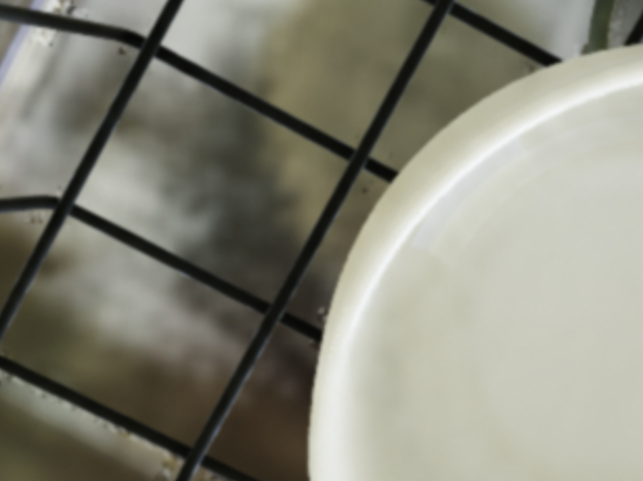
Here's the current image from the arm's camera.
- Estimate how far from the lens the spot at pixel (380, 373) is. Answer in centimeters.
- around 21.5 cm
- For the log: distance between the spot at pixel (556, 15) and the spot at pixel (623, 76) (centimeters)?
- around 15.9 cm
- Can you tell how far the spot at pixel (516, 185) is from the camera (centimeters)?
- around 21.5 cm
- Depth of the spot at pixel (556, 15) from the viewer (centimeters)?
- around 31.6 cm
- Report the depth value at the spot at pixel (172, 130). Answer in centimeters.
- around 31.7 cm
